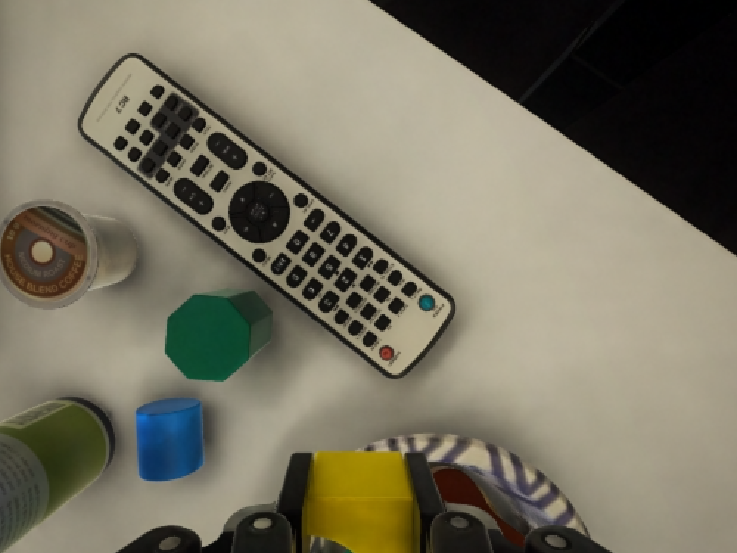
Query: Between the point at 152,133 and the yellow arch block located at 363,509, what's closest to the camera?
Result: the yellow arch block located at 363,509
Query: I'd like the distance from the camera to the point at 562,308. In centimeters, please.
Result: 23.5 cm
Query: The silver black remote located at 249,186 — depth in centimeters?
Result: 21.0 cm
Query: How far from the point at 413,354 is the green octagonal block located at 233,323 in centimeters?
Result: 8.5 cm
